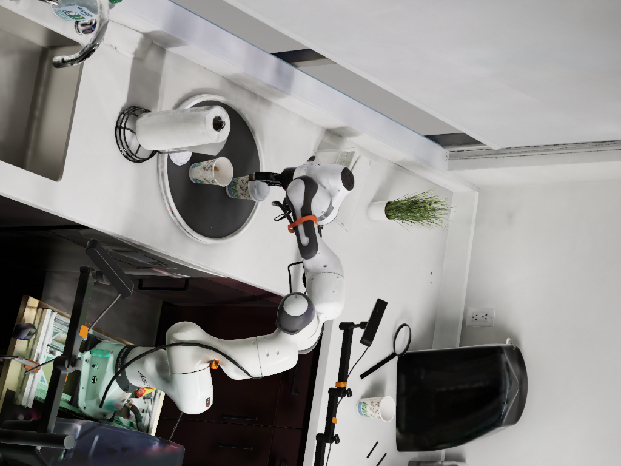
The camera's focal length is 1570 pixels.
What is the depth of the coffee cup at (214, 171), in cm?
471.0
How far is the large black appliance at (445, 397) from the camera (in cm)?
571.3
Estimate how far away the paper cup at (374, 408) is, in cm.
535.4
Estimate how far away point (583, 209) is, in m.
5.499
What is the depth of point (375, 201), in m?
5.478
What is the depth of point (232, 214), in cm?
487.3
